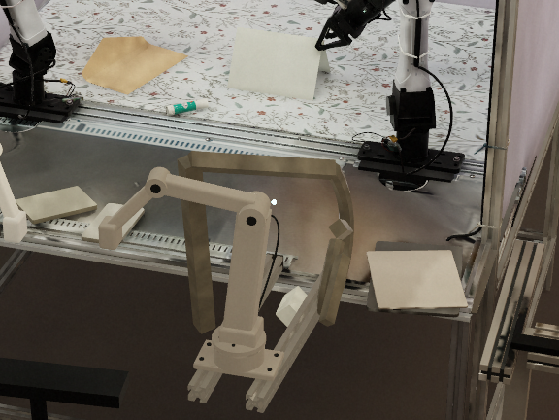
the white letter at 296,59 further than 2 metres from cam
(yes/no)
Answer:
Yes.
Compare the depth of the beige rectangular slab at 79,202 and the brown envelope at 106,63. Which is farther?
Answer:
brown envelope
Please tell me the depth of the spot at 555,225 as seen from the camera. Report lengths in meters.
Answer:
4.32
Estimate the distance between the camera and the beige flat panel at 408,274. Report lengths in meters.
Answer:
3.06
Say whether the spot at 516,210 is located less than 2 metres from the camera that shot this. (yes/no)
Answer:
No.
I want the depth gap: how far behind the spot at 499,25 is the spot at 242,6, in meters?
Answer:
1.10
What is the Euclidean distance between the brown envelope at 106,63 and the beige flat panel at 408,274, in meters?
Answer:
1.02
